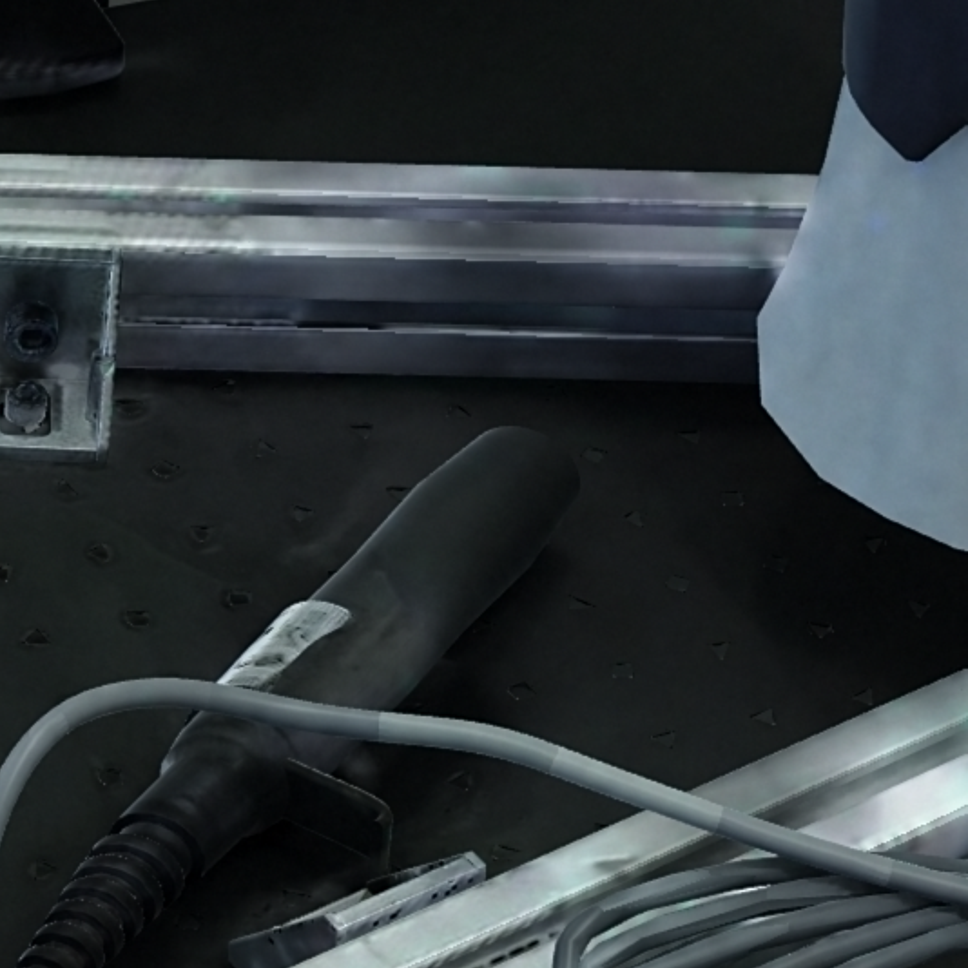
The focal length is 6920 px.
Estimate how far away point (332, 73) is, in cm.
181.0
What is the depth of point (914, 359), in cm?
155.5
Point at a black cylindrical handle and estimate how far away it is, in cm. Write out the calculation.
Position in the image: (439, 568)
Edges: (366, 541), (460, 635)
Apparent size = sqrt((460 - 366)^2 + (635 - 541)^2) = 133 px
True size: about 3.1 cm
Depth = focal length * true size / apparent size = 6920 * 3.1 / 133 = 161.3 cm
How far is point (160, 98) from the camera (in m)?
1.800
